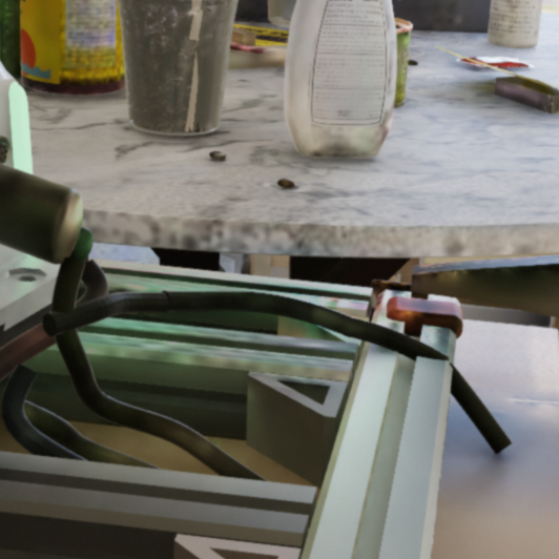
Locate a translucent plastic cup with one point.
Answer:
(158, 49)

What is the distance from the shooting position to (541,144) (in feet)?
3.220

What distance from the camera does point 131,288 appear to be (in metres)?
0.630

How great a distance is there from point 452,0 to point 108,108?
549 millimetres

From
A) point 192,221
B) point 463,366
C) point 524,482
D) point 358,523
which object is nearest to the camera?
point 358,523

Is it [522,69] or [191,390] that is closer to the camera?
[191,390]

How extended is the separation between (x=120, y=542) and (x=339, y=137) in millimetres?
509

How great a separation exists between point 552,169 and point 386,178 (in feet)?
0.399

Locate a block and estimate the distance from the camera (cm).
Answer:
(524, 90), 110.6 cm

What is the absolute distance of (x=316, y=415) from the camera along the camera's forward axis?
1.680 ft

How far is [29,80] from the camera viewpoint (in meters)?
1.052

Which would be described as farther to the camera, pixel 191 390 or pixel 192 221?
pixel 192 221

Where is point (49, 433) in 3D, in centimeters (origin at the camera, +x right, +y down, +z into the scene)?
(-8.2, 5.5, 50.3)

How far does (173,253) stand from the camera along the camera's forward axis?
1157mm

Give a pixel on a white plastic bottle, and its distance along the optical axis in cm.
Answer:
[343,35], 87.9 cm

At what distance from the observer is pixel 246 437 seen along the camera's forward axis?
1.808 feet

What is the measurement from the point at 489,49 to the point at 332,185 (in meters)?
0.570

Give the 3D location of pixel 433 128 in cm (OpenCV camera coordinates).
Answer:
(11.2, -11.0, 101.1)

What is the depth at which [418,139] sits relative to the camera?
0.976 meters

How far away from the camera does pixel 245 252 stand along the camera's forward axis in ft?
2.521
